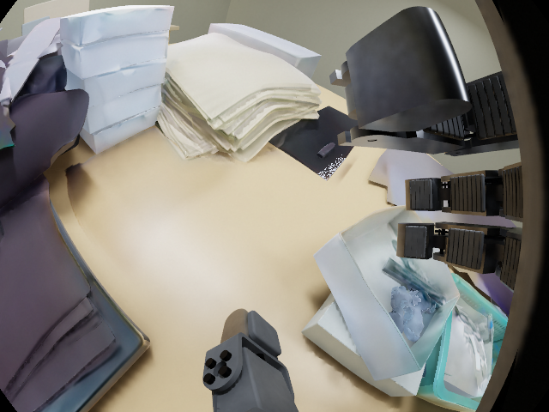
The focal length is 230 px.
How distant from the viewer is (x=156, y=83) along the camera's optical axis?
0.279 metres

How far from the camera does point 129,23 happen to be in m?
0.174

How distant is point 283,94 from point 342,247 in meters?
0.292

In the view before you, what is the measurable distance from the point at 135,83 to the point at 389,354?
16.70 inches

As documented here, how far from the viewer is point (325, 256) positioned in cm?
19.0

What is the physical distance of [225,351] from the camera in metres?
0.064

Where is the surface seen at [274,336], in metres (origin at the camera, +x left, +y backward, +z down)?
(0.000, -0.092, 0.059)

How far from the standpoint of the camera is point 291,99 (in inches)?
14.77

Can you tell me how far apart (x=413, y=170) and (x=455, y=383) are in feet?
1.617

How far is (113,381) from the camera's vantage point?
0.109 metres

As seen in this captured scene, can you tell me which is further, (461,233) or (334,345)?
(334,345)

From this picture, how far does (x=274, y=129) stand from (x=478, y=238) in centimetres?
34.0

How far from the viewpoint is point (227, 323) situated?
9.3 centimetres

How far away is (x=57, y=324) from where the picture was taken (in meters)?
0.103

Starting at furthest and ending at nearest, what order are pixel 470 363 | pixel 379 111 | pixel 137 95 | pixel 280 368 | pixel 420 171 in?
pixel 420 171
pixel 137 95
pixel 470 363
pixel 280 368
pixel 379 111

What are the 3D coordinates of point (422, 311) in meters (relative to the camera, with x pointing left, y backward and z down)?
(-0.155, -0.185, 0.110)

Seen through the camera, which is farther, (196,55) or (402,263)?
(196,55)

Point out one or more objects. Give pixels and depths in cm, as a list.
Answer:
- white box (110,22): 15.3 cm
